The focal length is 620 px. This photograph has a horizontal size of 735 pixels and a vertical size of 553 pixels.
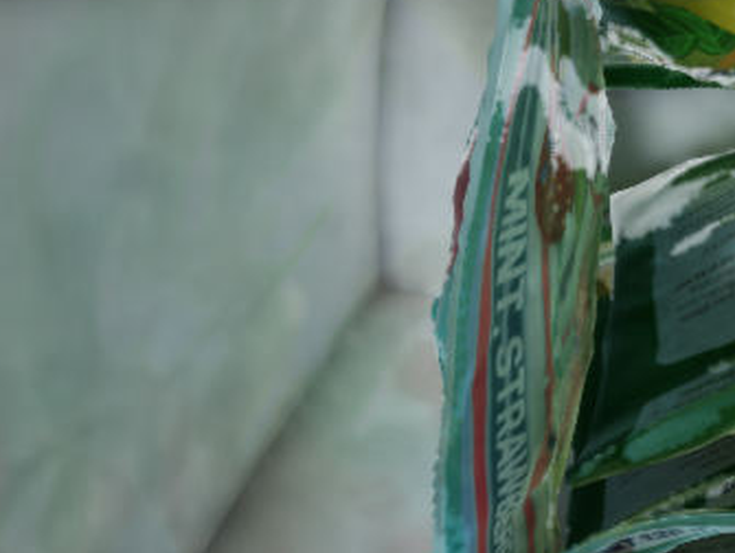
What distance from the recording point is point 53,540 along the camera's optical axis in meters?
0.083

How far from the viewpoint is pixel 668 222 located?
115 mm

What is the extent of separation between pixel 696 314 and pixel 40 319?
0.098 metres

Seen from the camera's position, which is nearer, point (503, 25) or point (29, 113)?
point (503, 25)

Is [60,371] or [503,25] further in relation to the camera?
[60,371]

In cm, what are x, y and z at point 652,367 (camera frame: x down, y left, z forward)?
(1.4, -4.2, 8.5)

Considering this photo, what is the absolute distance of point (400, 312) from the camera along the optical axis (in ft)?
0.740

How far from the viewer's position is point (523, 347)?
0.064 m

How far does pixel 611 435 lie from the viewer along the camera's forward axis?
78 mm

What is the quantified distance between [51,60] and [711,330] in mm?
101

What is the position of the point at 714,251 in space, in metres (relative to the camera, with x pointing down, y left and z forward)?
(-0.004, -0.057, 0.092)

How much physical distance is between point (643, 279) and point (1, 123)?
0.105m

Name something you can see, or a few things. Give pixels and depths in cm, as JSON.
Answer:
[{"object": "teal snack bag", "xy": [494, 413], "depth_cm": 6.4}]

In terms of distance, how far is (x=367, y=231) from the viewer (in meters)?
0.222

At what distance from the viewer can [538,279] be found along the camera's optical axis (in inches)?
2.48

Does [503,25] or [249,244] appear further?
[249,244]

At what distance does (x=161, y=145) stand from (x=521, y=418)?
7.4cm

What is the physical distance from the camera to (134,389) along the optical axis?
0.340 ft
